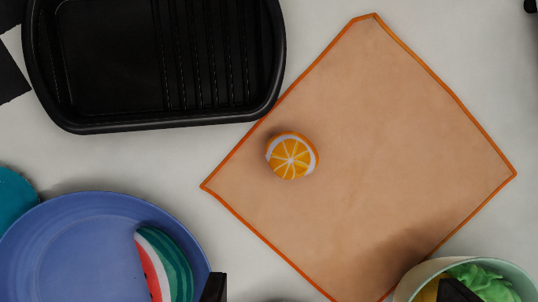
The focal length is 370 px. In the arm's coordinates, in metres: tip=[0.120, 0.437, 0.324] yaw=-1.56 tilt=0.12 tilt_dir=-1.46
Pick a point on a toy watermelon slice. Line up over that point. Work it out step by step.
Toy watermelon slice: at (153, 242)
Where the gripper would land: (259, 177)
Offset right in the picture ≈ -0.119 m
Offset up in the picture ≈ -0.065 m
Picture right, in the arm's axes = (cos(yaw), sin(yaw)) = (cos(-1.56), sin(-1.56)) = (0.011, -1.000)
Picture up, in the arm's axes = (-sin(yaw), cos(yaw)) = (1.000, 0.011)
Move = offset right × picture right + offset up × picture up = -0.119 × (0.011, -1.000) + (-0.065) × (1.000, 0.011) = (-0.066, 0.118) m
New position = tip + move = (0.120, 0.437) + (-0.066, 0.118) = (0.054, 0.555) m
Distance to move = √((-0.066)² + 0.118²) = 0.135 m
Already lined up (within 0.02 m)? 0.135 ≥ 0.02, so no
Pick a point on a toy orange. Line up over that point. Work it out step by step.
Toy orange: at (294, 146)
Where the gripper would land: (259, 177)
Offset right in the picture ≈ 0.029 m
Offset up in the picture ≈ 0.040 m
Picture right, in the arm's axes = (cos(yaw), sin(yaw)) = (cos(-1.56), sin(-1.56)) = (0.011, -1.000)
Picture up, in the arm's axes = (-sin(yaw), cos(yaw)) = (1.000, 0.011)
Move = offset right × picture right + offset up × picture up = 0.029 × (0.011, -1.000) + 0.040 × (1.000, 0.011) = (0.040, -0.029) m
New position = tip + move = (0.120, 0.437) + (0.040, -0.029) = (0.160, 0.408) m
Distance to move = √(0.040² + (-0.029)²) = 0.049 m
Already lined up (within 0.02 m)? 0.049 ≥ 0.02, so no
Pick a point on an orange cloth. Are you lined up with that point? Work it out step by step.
Orange cloth: at (388, 193)
Where the gripper would land: (259, 177)
Offset right in the picture ≈ 0.159 m
Offset up in the picture ≈ -0.020 m
Picture right, in the arm's axes = (cos(yaw), sin(yaw)) = (cos(-1.56), sin(-1.56)) = (0.011, -1.000)
Picture up, in the arm's axes = (-sin(yaw), cos(yaw)) = (1.000, 0.011)
Move = offset right × picture right + offset up × picture up = 0.159 × (0.011, -1.000) + (-0.020) × (1.000, 0.011) = (-0.018, -0.159) m
New position = tip + move = (0.120, 0.437) + (-0.018, -0.159) = (0.102, 0.278) m
Distance to move = √((-0.018)² + (-0.159)²) = 0.160 m
Lined up (within 0.02 m)? 0.160 ≥ 0.02, so no
